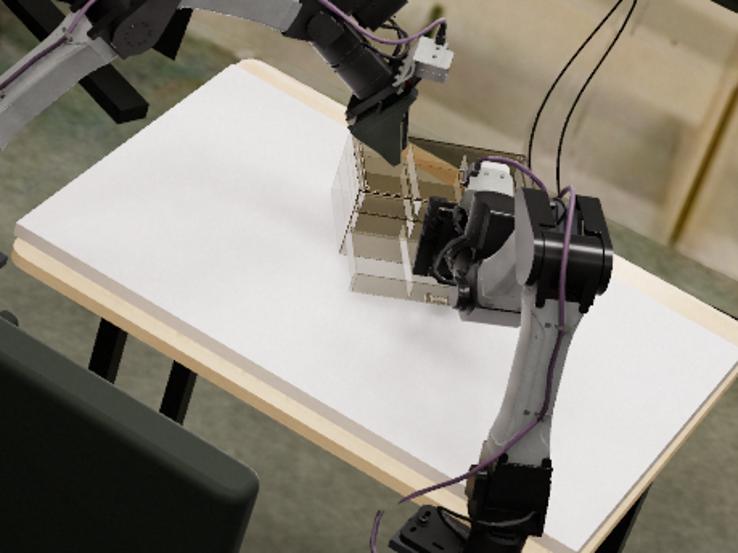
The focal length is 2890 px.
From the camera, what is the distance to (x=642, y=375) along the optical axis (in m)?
3.62

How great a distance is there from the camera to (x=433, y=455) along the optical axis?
339.9cm

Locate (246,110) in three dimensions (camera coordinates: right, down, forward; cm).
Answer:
(-16.3, -22.2, 384.6)

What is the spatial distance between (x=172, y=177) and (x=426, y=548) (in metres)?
0.70

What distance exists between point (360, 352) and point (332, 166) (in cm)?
37.3

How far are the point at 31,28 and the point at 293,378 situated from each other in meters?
1.82

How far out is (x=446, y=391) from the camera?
349.7 centimetres

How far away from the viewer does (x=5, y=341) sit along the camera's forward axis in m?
2.79

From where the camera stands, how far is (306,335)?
11.519 ft

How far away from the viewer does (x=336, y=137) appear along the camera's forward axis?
385.1cm

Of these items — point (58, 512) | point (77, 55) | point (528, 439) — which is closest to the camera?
point (58, 512)

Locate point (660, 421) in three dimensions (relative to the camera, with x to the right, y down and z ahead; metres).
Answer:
(0.359, 0.179, 3.559)

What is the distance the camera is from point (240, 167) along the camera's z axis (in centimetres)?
374.2

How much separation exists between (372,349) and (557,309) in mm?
464

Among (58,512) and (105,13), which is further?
(105,13)

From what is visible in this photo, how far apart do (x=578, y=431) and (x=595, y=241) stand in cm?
45.5

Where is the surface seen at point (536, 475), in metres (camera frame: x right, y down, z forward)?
(0.183, 0.218, 3.167)

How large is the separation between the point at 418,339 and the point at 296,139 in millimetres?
403

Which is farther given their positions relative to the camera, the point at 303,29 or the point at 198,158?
the point at 198,158

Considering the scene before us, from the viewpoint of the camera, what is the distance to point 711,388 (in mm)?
3639

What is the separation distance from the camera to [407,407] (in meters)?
3.46

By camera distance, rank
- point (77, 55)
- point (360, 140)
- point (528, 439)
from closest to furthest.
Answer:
point (528, 439) < point (77, 55) < point (360, 140)

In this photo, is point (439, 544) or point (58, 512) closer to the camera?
point (58, 512)
